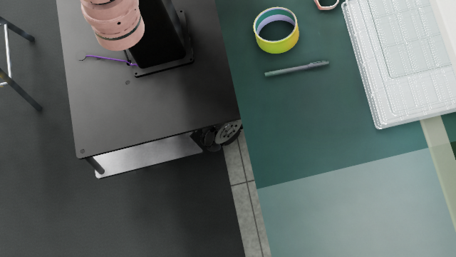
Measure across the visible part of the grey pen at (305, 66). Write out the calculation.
Actual size ≈ 13.7 cm
Edges: (265, 75), (329, 62)
Size in pixels = √((329 - 265)² + (75 - 62)²) = 65 px
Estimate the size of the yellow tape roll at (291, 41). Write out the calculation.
Actual size ≈ 9.8 cm
Edges: (271, 7), (282, 52)
Size in pixels = √((282 - 271)² + (52 - 7)²) = 46 px
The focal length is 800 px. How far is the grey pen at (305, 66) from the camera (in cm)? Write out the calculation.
Depth = focal length · actual size / size in pixels = 800 · 13.7 / 65 = 168.6 cm
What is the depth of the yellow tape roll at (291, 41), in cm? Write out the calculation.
Depth = focal length · actual size / size in pixels = 800 · 9.8 / 46 = 170.4 cm
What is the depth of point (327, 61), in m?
1.694
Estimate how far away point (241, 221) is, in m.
2.395
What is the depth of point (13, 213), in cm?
252.4
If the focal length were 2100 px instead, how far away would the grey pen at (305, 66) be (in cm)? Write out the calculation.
Depth = focal length · actual size / size in pixels = 2100 · 13.7 / 65 = 442.6 cm
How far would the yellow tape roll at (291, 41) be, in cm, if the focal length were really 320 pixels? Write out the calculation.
Depth = focal length · actual size / size in pixels = 320 · 9.8 / 46 = 68.2 cm
